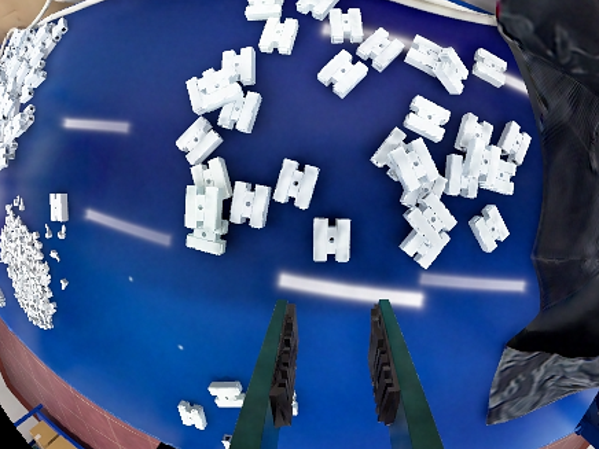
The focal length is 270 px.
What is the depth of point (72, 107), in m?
0.133
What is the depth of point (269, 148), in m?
0.134
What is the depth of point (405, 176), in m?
0.118
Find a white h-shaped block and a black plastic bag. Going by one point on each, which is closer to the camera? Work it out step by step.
White h-shaped block: pixel (342, 229), depth ≈ 12.7 cm
Black plastic bag: pixel (579, 48), depth ≈ 10.4 cm
Depths: 10.4 < 12.7
Closer to the camera: black plastic bag
